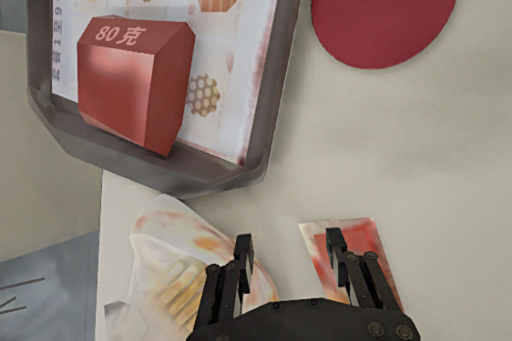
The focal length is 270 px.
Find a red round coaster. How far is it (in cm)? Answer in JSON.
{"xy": [361, 0], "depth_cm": 18.3}
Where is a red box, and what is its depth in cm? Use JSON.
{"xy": [142, 65], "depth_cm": 21.2}
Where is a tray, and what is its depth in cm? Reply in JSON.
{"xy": [83, 141], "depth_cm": 28.4}
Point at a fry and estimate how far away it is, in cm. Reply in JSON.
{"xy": [179, 282], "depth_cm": 23.3}
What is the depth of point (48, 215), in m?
0.499
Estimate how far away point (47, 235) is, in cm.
49.9
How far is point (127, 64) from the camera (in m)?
0.219
